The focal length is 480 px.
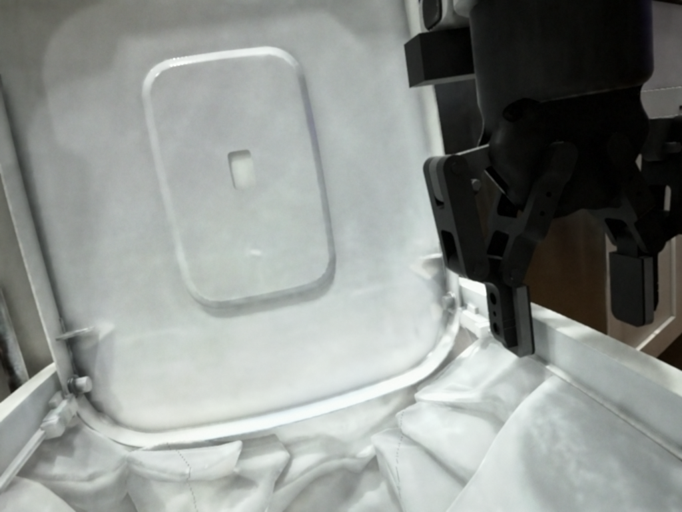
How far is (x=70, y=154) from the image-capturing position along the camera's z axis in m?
0.30

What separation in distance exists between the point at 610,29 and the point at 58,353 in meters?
0.33

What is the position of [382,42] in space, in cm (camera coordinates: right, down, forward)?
(2.8, -14.5, 32.8)

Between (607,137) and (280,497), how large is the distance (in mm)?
297

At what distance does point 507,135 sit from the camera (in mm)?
216

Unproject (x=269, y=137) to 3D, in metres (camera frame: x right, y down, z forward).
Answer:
(-0.047, -0.079, 0.319)

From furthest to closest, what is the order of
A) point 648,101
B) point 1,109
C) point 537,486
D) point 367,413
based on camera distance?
point 648,101 > point 367,413 > point 1,109 > point 537,486

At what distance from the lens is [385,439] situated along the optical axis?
0.32 metres

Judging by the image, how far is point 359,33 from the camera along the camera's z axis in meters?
0.33

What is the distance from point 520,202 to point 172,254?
0.708 feet

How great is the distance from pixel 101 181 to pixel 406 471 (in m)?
0.27

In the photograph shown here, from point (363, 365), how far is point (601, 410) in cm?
16.7

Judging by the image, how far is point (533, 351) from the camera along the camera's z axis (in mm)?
237

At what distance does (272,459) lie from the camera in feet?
1.04

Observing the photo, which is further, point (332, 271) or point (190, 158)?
point (332, 271)

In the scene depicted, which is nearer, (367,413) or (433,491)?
(433,491)

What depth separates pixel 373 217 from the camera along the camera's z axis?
33.8 centimetres

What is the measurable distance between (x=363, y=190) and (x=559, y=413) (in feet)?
0.62

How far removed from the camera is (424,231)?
0.34 metres

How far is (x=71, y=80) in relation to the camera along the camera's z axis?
29.6cm

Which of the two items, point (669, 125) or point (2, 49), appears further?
point (2, 49)

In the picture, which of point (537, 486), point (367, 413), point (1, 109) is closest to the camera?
point (537, 486)

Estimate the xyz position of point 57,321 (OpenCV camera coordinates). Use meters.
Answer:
(-0.176, 0.040, 0.299)
